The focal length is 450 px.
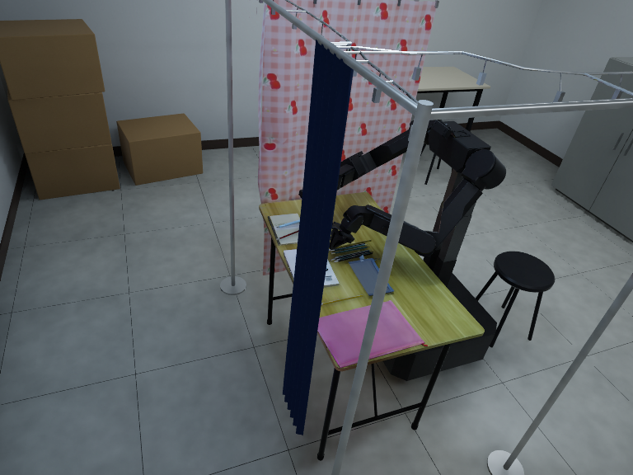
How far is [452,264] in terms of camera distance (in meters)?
2.262

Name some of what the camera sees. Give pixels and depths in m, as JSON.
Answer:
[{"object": "cream notebook", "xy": [274, 221], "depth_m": 2.104}]

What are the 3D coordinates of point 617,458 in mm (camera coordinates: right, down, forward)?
(1415, 1036, 2135)

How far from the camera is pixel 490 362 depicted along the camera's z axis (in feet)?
8.286

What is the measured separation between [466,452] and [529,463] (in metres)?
0.285

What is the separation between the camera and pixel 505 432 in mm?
2186

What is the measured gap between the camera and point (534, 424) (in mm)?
1816

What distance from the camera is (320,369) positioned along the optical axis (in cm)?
238.0

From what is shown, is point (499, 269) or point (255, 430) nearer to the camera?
point (255, 430)

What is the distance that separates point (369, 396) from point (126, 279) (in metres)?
1.607

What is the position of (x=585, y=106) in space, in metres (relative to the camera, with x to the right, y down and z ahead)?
(0.497, -0.241, 0.840)

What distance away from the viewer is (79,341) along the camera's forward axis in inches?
93.42

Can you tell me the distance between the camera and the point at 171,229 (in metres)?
3.219

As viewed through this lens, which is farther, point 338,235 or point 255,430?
point 255,430

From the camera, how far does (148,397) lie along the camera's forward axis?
84.90 inches

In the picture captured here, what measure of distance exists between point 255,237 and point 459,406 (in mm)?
1727

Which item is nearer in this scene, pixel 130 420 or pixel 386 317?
pixel 386 317

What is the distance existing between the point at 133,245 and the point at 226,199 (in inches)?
32.79
